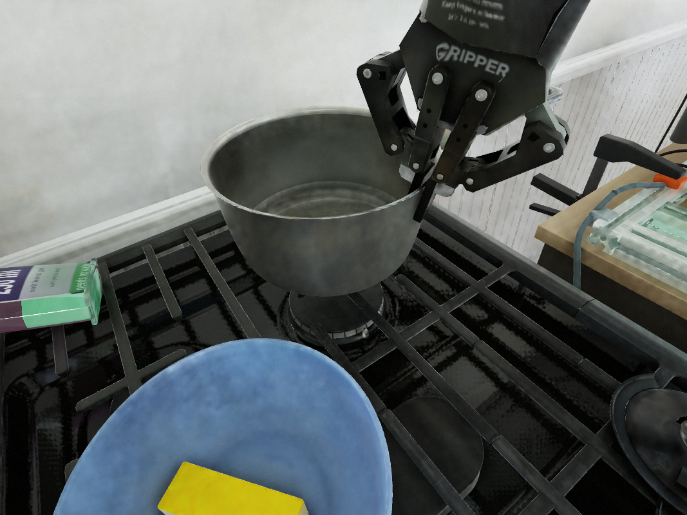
### What's the range from the camera to the grey pot @ (329, 215)?
39 centimetres

### Could you estimate how far the spot at (571, 458) is from the camera?
30 centimetres

### Tell me how far into the scene the stove @ (549, 491) sits, measured from the camera.
23 centimetres

### How far into the scene is the spot at (364, 352), counting from the camera?
39 centimetres

### Work out how far the spot at (346, 493) is from the camera's viewpoint.
23 centimetres

### Give me the depth of the spot at (651, 162).
57 centimetres

### Is the spot at (635, 191) at less than 40 centimetres from the camera? (yes/no)
no

### The spot at (319, 329) or the spot at (202, 266), which one's closer?
the spot at (319, 329)

